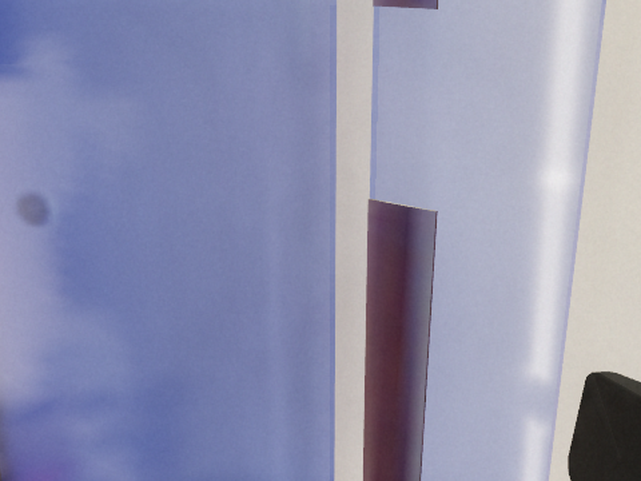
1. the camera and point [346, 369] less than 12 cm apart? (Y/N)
N.
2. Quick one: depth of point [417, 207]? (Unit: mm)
That's 83 mm.
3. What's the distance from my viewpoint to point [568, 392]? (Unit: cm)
Approximately 20.0 cm.
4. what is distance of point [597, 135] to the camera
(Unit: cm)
Roughly 17.7 cm from the viewpoint.
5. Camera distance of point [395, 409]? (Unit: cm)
Approximately 9.3 cm.
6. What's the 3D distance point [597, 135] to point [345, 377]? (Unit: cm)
Around 9.8 cm.
